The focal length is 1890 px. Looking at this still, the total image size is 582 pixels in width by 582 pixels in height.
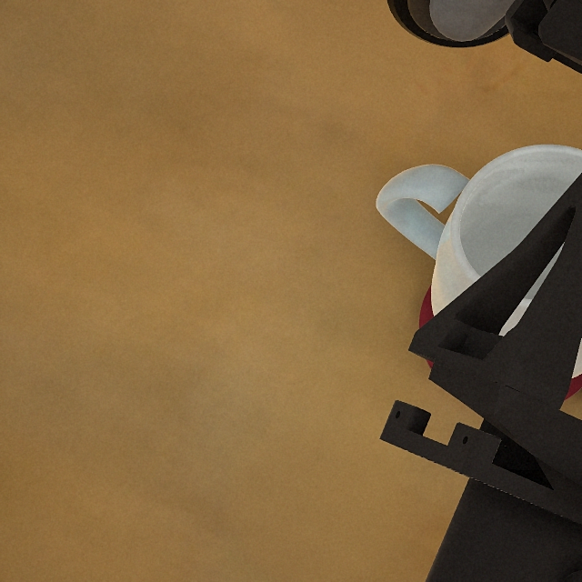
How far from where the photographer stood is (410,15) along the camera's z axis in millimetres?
799

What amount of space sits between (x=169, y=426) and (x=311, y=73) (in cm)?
20.8

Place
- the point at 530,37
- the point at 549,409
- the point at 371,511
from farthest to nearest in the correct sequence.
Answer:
the point at 371,511 → the point at 530,37 → the point at 549,409

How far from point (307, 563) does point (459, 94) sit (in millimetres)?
262

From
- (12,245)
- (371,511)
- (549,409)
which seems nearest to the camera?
(549,409)

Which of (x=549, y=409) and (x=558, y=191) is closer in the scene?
(x=549, y=409)

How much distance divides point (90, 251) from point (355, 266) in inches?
5.19

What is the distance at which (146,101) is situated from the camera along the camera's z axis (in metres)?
0.978

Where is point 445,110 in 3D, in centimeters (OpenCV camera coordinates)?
(7.9, -9.2, 96.9)

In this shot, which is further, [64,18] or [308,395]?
[64,18]

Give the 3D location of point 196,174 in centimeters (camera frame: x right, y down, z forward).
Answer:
(-4.8, -5.9, 95.8)

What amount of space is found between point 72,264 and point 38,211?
0.035m

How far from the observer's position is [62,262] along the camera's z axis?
93.8 cm

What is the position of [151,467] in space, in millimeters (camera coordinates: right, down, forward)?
(-66, 83, 889)

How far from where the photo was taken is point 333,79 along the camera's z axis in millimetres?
980

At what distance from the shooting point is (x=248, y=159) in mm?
960

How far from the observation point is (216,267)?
93.4 centimetres

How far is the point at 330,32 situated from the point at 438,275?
0.201m

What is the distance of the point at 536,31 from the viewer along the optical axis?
0.672 metres

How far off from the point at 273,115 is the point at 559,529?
0.461 metres

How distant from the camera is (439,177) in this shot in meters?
0.837

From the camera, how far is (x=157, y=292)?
3.049ft

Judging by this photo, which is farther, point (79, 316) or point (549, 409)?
point (79, 316)
